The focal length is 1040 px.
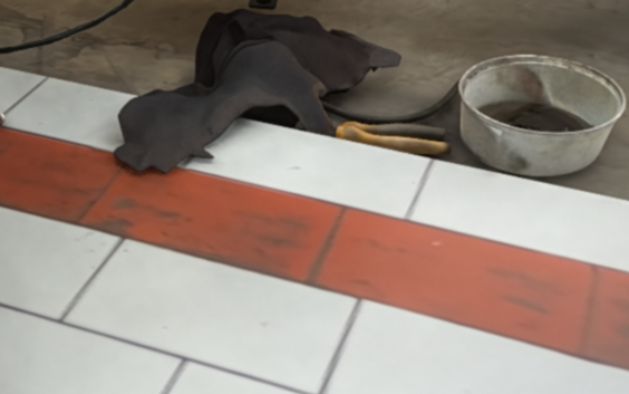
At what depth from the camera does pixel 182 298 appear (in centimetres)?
79.6

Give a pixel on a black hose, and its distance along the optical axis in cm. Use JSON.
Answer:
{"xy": [335, 109], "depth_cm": 107.6}

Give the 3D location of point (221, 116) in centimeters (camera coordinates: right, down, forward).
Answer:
(-8.7, -7.5, 96.5)

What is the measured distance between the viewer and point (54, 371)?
2.410ft

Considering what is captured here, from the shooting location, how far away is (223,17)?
1.122 metres

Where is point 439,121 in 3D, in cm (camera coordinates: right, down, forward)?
(12.9, -7.8, 107.6)

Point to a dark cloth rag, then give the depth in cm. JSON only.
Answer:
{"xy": [255, 51], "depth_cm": 101.5}

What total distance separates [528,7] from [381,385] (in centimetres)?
68.9

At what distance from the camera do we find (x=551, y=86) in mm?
1077

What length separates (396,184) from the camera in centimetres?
91.8

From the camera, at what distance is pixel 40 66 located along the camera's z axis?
116.4 centimetres

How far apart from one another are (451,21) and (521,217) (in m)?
0.428

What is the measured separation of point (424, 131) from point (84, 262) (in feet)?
1.243

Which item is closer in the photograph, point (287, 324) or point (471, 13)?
point (287, 324)

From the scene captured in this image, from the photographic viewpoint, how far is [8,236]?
2.802 ft

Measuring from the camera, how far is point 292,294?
0.801 metres

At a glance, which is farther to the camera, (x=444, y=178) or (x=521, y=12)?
(x=521, y=12)

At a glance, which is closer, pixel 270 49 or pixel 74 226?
pixel 74 226

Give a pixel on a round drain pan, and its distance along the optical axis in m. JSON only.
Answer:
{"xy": [592, 97], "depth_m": 1.050}

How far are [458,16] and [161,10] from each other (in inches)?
14.29
